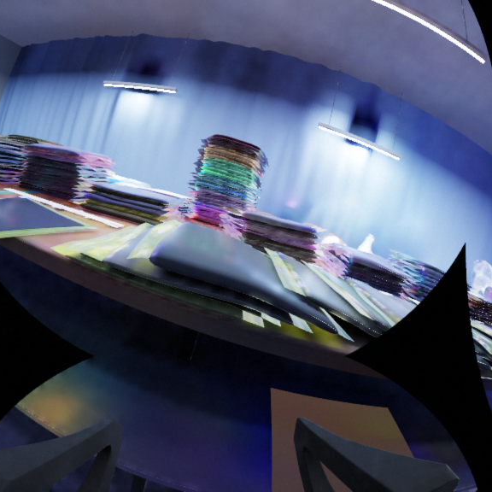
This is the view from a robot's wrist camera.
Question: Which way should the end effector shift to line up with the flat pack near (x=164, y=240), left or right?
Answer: With respect to the fingers, the flat pack near (x=164, y=240) is located on the left.

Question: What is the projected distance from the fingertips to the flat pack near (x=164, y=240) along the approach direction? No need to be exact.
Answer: The approach-axis offset between the TCP and the flat pack near (x=164, y=240) is 28 centimeters.

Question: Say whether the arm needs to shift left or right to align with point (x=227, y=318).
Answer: In this image, point (x=227, y=318) sits on the gripper's right.

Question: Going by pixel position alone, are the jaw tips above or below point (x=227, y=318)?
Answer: In the photo, the jaw tips are below point (x=227, y=318).

